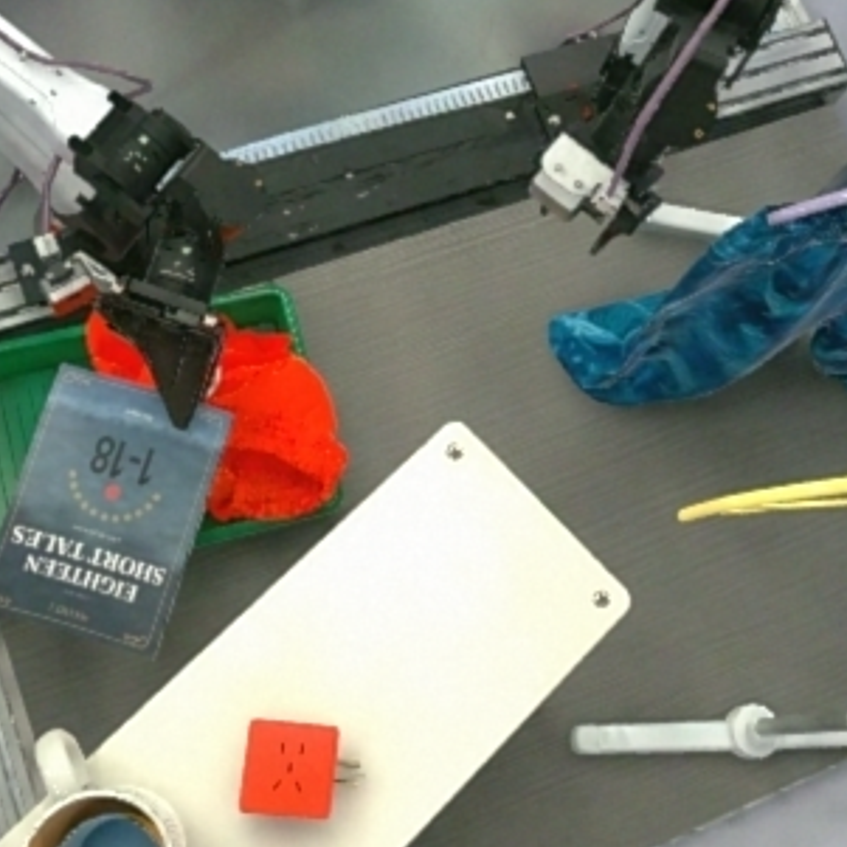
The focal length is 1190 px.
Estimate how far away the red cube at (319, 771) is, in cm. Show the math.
Actual span ≈ 8.3 cm
Endpoints: (244, 765), (365, 776)
Span in the image = sqrt((365 - 244)^2 + (776 - 765)^2) = 121 px
Distance = focal length * actual span / span in the image = 1190 * 8.3 / 121 = 81.6 cm
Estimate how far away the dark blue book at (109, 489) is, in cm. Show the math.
Actual span ≈ 20.8 cm
Endpoints: (63, 629), (144, 385)
Span in the image = sqrt((144 - 63)^2 + (629 - 385)^2) = 257 px
Distance = focal length * actual span / span in the image = 1190 * 20.8 / 257 = 96.3 cm
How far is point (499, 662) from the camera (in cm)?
88.2
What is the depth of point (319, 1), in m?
1.405
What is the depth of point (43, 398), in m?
1.229
